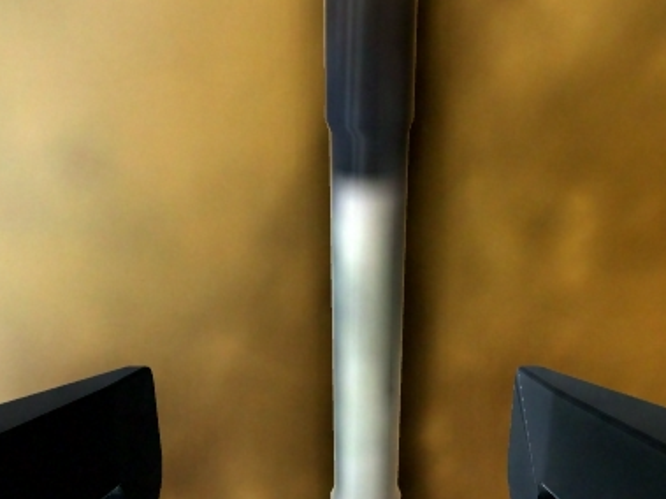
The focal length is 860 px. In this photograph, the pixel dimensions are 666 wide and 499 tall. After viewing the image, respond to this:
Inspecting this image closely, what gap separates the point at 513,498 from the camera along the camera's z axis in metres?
0.092

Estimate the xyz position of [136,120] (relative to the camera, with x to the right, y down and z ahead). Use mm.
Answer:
(-23, -15, 104)

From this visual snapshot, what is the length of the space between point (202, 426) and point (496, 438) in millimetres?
41

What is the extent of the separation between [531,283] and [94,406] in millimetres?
60

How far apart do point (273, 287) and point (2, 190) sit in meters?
0.035

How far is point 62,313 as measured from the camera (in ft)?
0.372

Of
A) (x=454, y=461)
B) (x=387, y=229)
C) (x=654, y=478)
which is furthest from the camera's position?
(x=454, y=461)

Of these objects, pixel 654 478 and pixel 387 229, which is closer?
pixel 654 478

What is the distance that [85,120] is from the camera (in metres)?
0.105

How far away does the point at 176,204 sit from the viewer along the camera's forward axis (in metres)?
0.108

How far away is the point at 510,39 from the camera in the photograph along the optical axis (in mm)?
100

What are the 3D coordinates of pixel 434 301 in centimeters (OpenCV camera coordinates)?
(1.3, 0.7, 11.1)

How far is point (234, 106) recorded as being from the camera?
103 millimetres

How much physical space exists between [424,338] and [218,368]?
0.028m

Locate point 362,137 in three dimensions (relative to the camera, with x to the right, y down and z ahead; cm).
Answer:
(0.3, -1.2, 9.4)

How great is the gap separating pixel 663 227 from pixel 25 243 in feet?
0.263

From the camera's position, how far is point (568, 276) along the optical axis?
0.110 m

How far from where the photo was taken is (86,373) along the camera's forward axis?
0.382ft

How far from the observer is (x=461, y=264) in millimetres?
110

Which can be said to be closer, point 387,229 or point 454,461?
point 387,229

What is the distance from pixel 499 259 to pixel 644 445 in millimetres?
56

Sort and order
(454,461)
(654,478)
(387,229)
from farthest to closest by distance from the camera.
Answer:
(454,461), (387,229), (654,478)

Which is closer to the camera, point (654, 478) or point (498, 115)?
point (654, 478)
